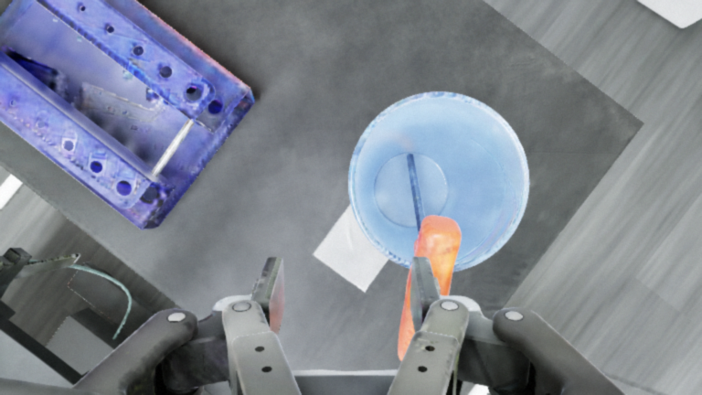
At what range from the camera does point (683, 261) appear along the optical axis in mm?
1374

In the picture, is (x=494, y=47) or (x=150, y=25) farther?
(x=494, y=47)

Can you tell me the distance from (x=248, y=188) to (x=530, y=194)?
0.209m

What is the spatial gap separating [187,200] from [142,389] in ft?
0.939

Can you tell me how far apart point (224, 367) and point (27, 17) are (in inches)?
14.67

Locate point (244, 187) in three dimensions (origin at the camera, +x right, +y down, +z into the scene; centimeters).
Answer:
(-7.9, -0.7, 41.8)

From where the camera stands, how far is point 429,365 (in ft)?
0.447

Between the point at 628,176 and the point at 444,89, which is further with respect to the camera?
the point at 628,176

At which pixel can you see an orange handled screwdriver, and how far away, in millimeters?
(439,246), 243 millimeters

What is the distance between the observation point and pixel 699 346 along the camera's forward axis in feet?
4.494

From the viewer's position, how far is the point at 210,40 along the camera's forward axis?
420mm

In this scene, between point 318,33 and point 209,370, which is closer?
point 209,370

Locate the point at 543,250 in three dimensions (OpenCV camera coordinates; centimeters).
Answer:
(14.2, 3.9, 41.4)

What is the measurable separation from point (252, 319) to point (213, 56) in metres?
0.302

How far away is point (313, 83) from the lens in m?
0.419

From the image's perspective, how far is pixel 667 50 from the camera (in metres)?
1.383

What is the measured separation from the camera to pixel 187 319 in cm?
16.4

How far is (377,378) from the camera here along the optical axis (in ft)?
0.465
